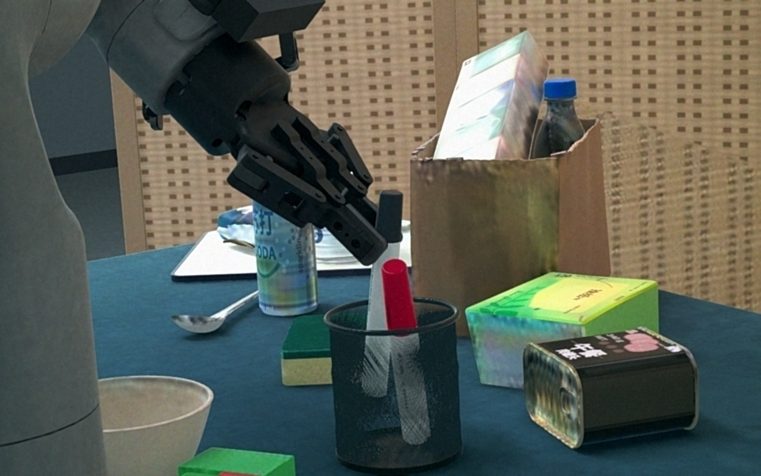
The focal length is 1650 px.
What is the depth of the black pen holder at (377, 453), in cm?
108.2
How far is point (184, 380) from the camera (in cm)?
110.2
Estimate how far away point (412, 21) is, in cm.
233.0
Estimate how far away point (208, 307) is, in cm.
153.0
